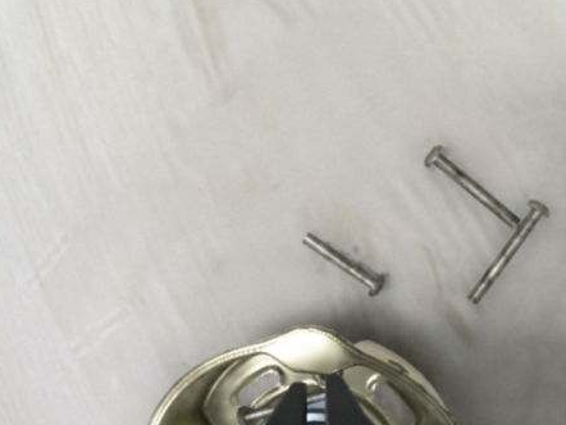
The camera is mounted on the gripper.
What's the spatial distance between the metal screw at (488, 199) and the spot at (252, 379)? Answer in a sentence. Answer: Taking depth into account, the metal screw at (488, 199) and the spot at (252, 379) are 8.9cm apart.
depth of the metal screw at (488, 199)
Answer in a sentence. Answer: From where the picture was taken, the metal screw at (488, 199) is about 14.6cm away.
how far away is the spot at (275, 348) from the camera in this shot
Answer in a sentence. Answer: The distance between the lens and the spot at (275, 348) is 13.1cm.
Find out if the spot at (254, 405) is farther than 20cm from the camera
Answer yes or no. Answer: no
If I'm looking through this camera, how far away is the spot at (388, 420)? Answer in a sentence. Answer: The spot at (388, 420) appears at a camera distance of 15.6cm.
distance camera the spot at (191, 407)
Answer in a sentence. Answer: Looking through the camera, the spot at (191, 407) is about 16.3cm away.
